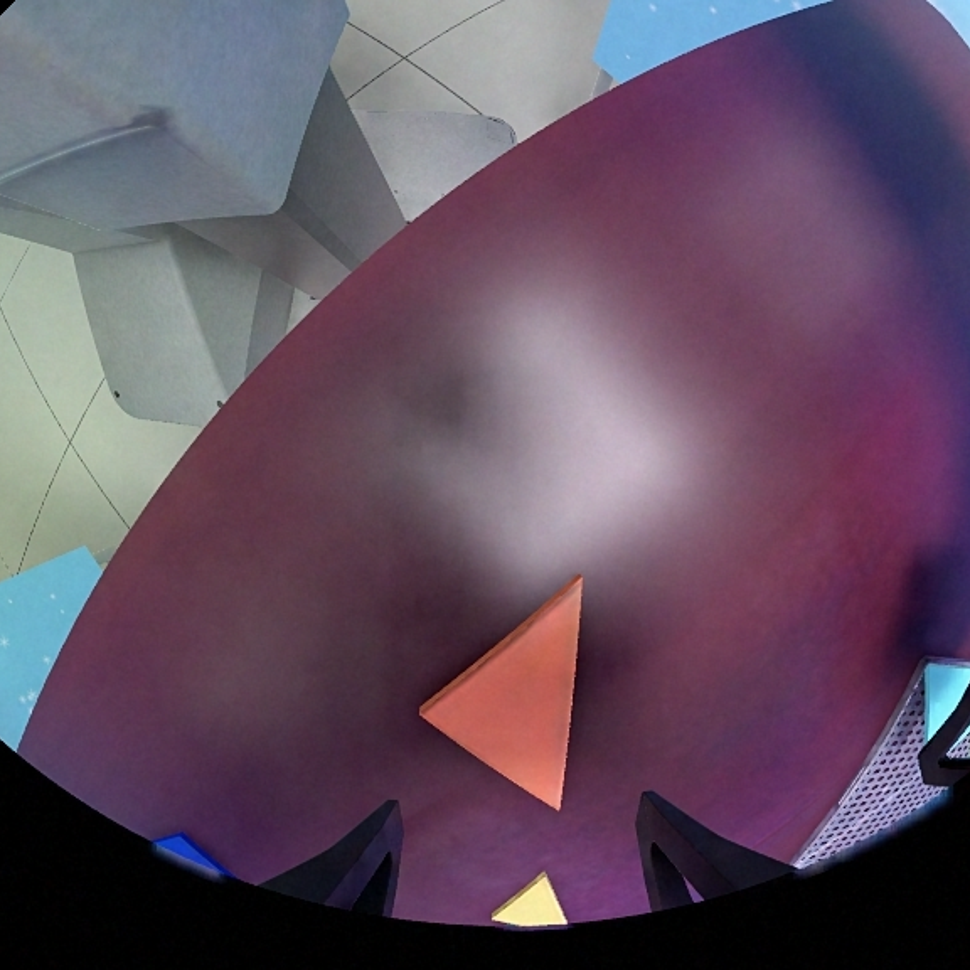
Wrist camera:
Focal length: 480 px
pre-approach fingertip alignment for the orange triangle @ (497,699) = Left 0.6 centimeters / up 1.8 centimeters
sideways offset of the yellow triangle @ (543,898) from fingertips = Right 1.3 centimeters
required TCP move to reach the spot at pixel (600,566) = Right 2.4 centimeters / up 6.1 centimeters / forward 3.7 centimeters
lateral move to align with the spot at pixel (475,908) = Left 1.8 centimeters
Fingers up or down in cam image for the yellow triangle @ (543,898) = Down
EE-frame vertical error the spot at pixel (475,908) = Down 12.2 centimeters
